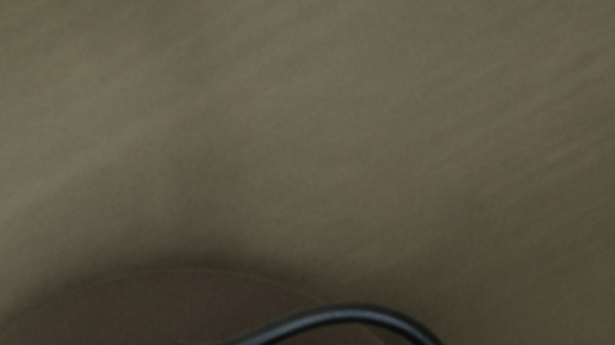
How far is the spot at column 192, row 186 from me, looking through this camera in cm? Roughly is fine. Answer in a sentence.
I'd estimate 22 centimetres.

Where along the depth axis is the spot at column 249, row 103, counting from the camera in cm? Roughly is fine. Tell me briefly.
22 centimetres, roughly.

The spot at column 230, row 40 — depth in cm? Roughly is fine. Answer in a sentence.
It's roughly 21 centimetres from the lens.

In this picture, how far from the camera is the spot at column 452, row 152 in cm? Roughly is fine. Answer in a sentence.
It's roughly 22 centimetres from the lens.

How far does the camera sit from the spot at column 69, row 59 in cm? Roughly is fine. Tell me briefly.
21 centimetres.

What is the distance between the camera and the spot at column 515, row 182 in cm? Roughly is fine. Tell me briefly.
Roughly 23 centimetres.

